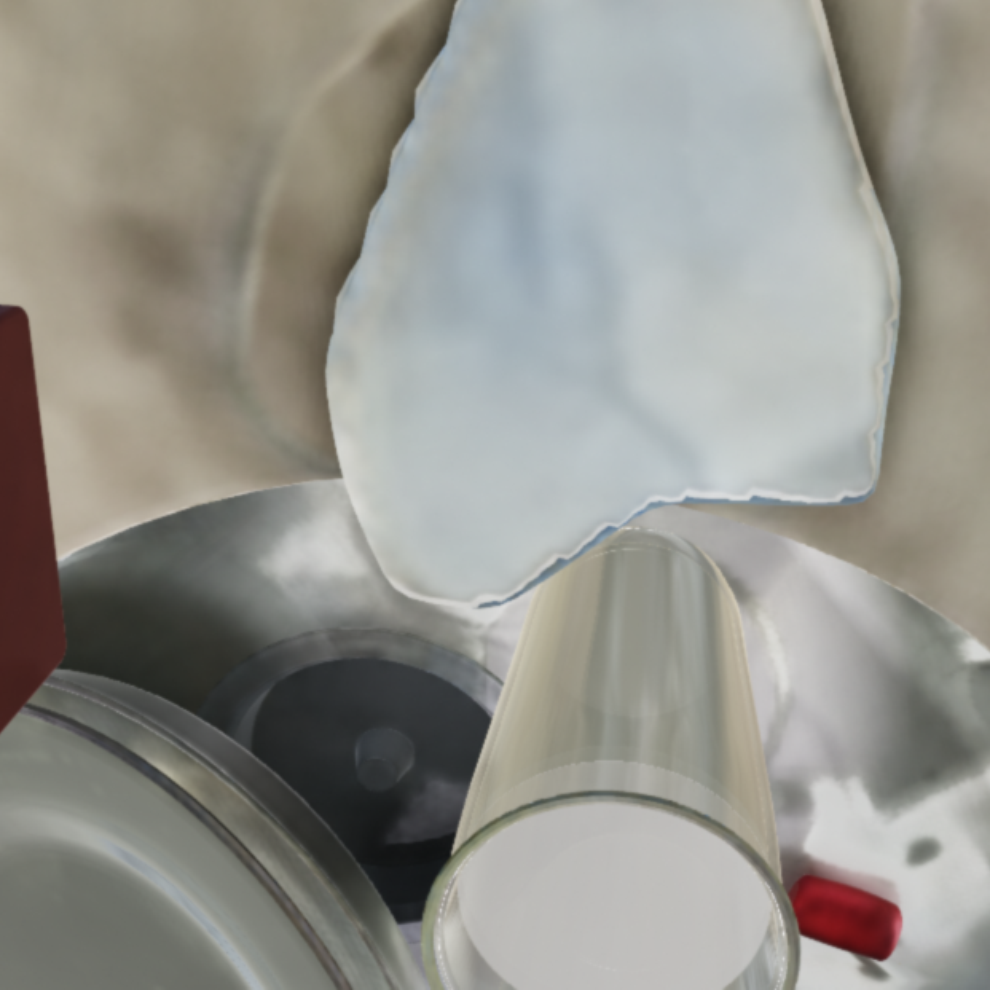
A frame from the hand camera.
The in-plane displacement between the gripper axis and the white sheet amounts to 0.001 meters to the left and 0.018 meters up.
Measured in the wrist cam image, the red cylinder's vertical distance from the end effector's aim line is 0.231 meters down.
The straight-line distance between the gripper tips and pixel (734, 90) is 0.048 meters.
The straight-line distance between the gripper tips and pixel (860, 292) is 0.050 meters.
